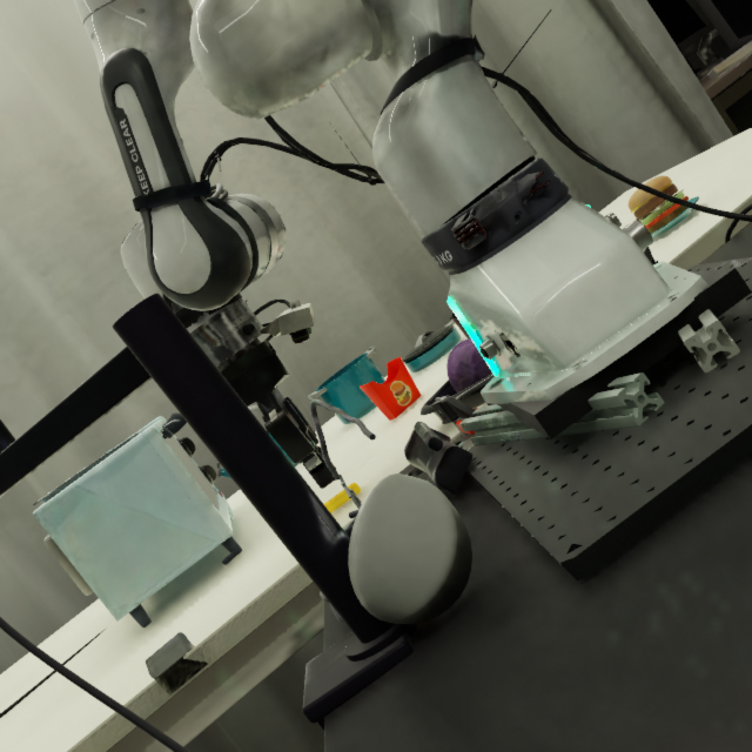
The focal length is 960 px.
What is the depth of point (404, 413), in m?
1.413
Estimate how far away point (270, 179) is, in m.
2.134
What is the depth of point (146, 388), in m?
2.052
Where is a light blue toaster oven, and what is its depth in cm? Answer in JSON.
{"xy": [175, 499], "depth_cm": 123.4}
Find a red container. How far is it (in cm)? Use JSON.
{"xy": [387, 395], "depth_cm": 141.2}
